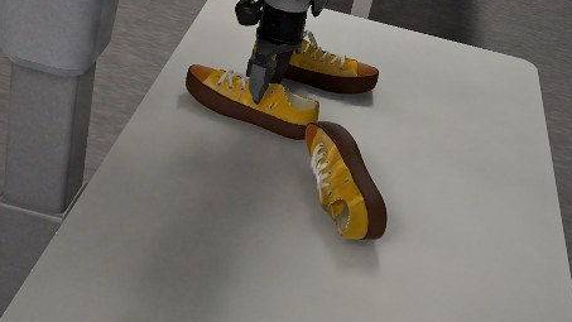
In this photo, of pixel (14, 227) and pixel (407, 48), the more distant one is pixel (407, 48).
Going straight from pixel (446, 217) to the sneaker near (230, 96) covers 40 cm.
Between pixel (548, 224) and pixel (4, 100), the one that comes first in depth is pixel (548, 224).
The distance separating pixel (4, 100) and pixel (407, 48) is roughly 146 cm.
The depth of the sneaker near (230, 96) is 154 cm.
